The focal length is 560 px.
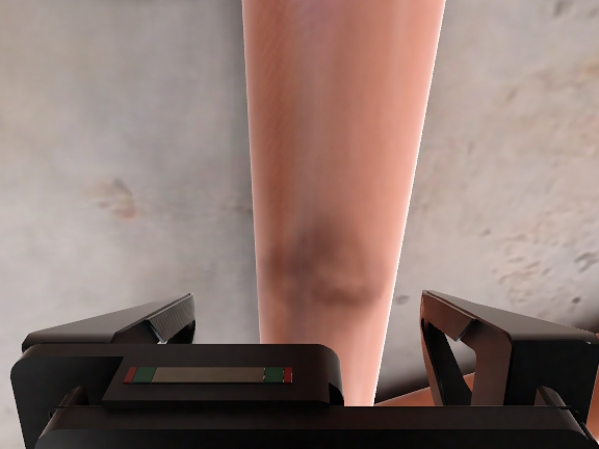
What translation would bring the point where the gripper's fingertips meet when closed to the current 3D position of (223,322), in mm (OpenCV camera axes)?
(-43, 18, 84)

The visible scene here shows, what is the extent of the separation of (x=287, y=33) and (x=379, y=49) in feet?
0.077

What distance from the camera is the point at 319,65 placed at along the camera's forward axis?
145 millimetres

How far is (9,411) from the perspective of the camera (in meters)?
0.315

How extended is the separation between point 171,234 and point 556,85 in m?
0.171

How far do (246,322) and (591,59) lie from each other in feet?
0.644

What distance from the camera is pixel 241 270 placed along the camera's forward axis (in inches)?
10.54

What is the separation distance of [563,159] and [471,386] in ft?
0.480

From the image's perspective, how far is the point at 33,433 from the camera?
128 millimetres

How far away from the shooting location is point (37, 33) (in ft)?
0.606

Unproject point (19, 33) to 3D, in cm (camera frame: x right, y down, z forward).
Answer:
(-9.1, -6.2, 18.4)

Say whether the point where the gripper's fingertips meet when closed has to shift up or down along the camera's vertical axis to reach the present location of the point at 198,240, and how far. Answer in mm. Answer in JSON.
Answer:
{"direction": "up", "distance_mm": 25}

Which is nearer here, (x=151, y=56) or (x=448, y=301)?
(x=448, y=301)

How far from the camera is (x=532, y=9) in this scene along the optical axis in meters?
0.202

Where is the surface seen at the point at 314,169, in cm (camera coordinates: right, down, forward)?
(0.4, -1.6, 16.6)

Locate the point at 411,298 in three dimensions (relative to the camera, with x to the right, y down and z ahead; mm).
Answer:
(59, 39, 298)

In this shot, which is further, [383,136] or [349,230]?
[349,230]

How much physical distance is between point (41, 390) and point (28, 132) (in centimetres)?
11.7

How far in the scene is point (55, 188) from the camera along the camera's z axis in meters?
0.224

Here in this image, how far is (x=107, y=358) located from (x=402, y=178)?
4.06 inches

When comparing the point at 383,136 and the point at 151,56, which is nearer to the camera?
the point at 383,136

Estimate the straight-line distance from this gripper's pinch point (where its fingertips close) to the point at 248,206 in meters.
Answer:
0.060

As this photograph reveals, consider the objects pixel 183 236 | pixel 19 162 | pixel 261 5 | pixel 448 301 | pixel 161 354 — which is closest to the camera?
pixel 161 354

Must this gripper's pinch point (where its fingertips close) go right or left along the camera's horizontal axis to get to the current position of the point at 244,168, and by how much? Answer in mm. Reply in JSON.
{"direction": "left", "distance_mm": 26}

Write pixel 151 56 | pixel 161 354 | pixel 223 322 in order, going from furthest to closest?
pixel 223 322, pixel 151 56, pixel 161 354

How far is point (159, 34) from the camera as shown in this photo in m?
0.190

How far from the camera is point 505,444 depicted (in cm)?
10.2
